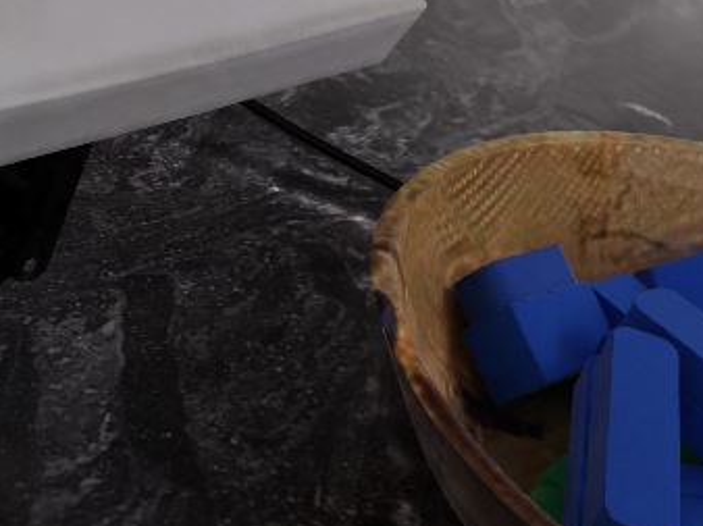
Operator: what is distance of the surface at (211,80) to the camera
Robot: In this image, the depth of the surface at (211,80) is roughly 26.2 cm.
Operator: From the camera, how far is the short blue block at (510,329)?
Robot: In camera coordinates, the short blue block at (510,329) has a depth of 61.0 cm.
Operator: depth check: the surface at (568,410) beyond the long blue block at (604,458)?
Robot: Yes.
